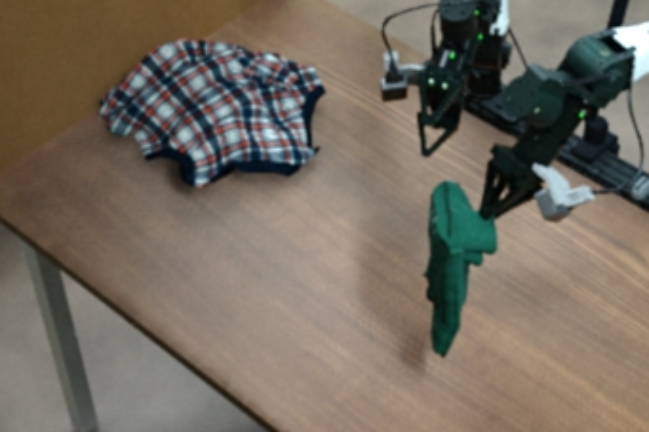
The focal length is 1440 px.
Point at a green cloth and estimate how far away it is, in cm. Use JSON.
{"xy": [450, 202], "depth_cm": 205.3}
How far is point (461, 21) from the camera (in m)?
2.145
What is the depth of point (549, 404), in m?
2.170
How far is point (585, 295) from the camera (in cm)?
230.3
